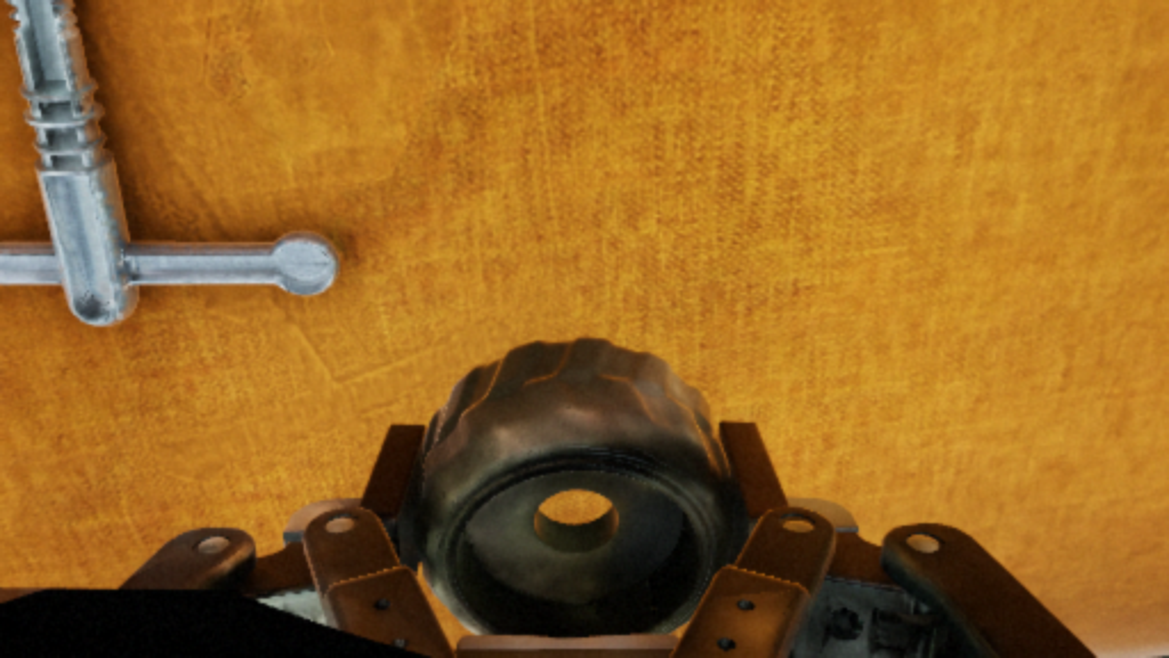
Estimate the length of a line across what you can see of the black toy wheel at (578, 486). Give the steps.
Real span ≈ 5.4 cm
Opposite edges: (418, 486), (732, 486)
Span in pixels = 732 - 418 = 314 px
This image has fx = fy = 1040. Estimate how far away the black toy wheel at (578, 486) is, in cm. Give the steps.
Depth = focal length × real span / span in pixels = 1040 × 5.4 / 314 = 17.9 cm
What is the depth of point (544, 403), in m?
0.173
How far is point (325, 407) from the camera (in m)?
0.295
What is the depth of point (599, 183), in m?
0.264
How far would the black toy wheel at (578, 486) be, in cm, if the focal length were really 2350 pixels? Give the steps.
Depth = focal length × real span / span in pixels = 2350 × 5.4 / 314 = 40.4 cm
